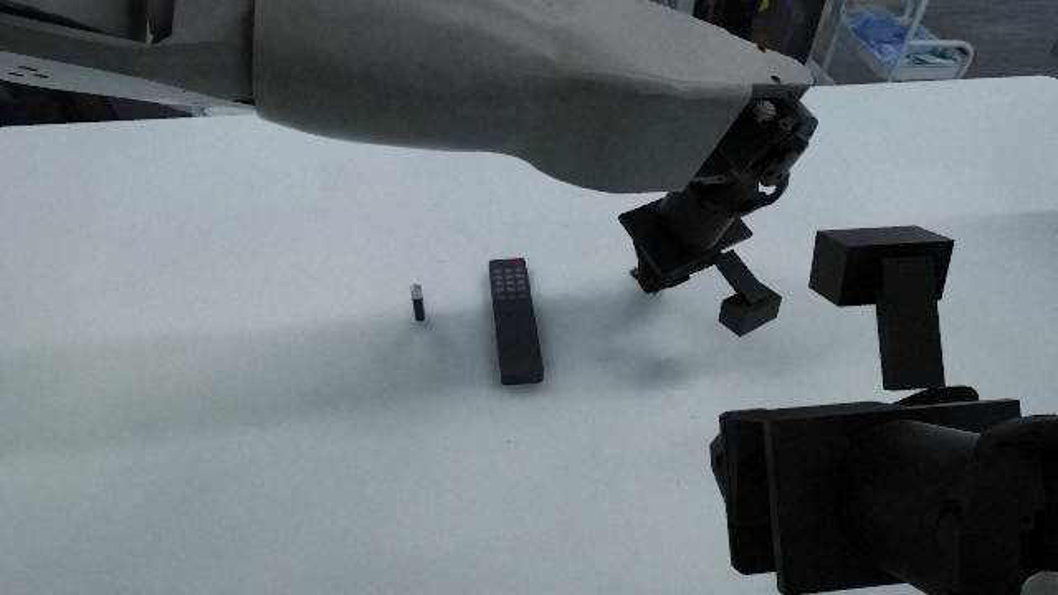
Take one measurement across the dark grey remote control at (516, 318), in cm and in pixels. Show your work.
Real size ≈ 3.8 cm
Edge pixels: (494, 321), (535, 317)
Size in pixels = √((535 - 494)² + (321 - 317)²) = 41 px
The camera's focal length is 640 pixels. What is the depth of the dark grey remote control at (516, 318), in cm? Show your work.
Depth = focal length · real size / size in pixels = 640 · 3.8 / 41 = 59.3 cm
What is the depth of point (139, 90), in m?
0.33
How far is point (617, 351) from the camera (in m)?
0.58
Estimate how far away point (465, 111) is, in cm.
34.6
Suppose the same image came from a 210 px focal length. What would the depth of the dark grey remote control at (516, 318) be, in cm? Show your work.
Depth = focal length · real size / size in pixels = 210 · 3.8 / 41 = 19.5 cm
